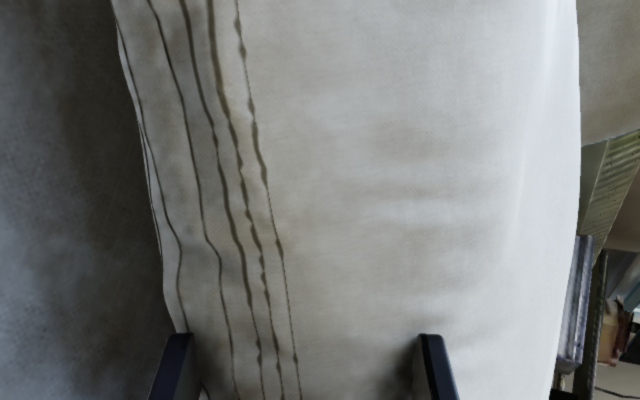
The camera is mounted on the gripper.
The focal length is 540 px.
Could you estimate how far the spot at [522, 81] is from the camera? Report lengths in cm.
Depth: 13.6 cm.
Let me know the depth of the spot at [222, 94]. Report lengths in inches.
4.0 in or so.
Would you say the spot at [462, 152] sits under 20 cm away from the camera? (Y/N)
Y
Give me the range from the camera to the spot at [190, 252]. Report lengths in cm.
I'd estimate 13.2 cm.
